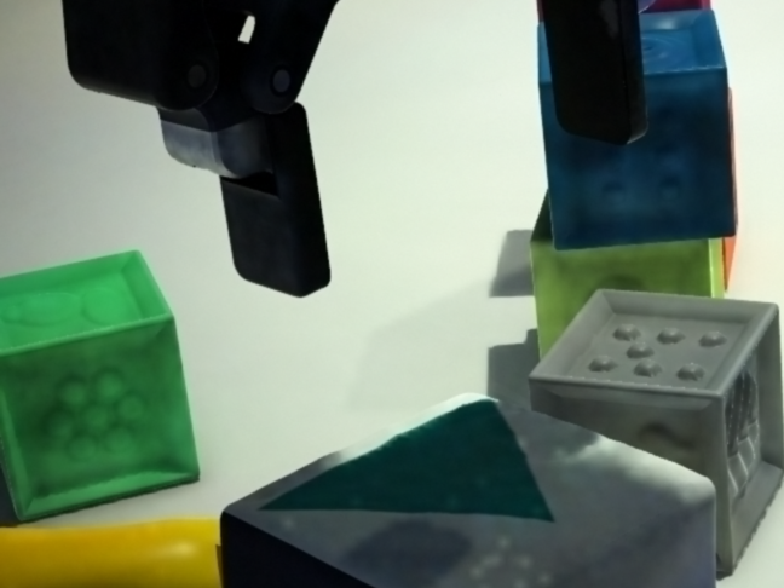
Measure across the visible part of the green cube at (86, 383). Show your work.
Physical size ≈ 7.5 cm
Opposite edges: (61, 264), (110, 499)
Size in the image = √((110 - 61)² + (499 - 264)²) = 240 px
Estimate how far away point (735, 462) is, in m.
0.612
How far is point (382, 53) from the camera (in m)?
1.015
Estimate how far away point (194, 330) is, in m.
0.766
